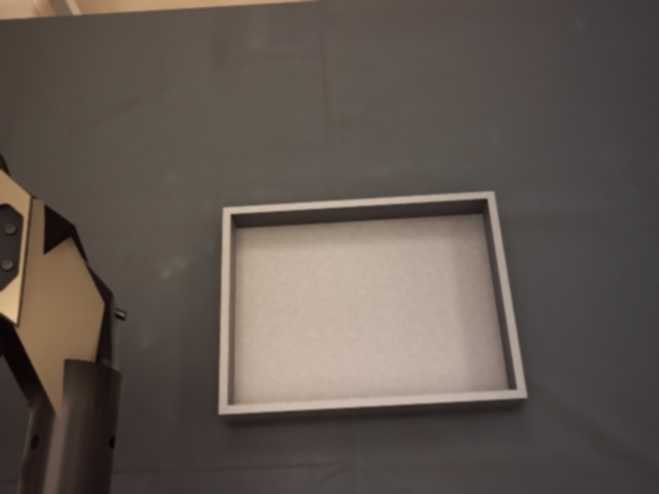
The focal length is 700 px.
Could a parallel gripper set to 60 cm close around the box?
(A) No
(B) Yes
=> (B)
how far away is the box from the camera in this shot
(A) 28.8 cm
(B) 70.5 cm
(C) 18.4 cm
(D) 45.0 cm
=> (B)
